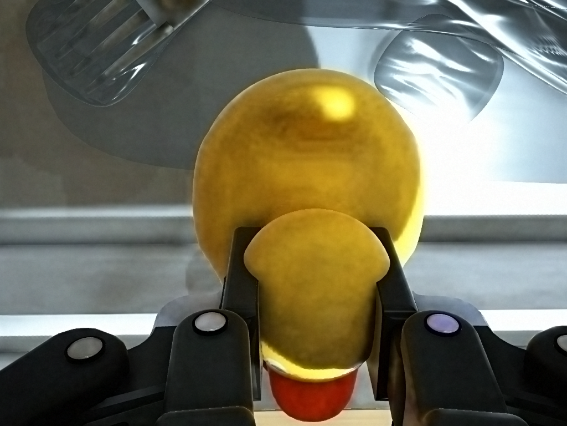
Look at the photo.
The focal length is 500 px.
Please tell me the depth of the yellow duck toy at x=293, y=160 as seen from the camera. Looks like 116 mm.
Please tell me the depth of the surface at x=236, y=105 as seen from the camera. Looks like 118 mm.
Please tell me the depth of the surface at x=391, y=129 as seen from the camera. Looks like 116 mm.
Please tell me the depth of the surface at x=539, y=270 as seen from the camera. Looks like 204 mm.
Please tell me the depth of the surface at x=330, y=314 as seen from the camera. Looks like 92 mm.
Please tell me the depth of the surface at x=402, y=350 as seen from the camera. Looks like 80 mm.
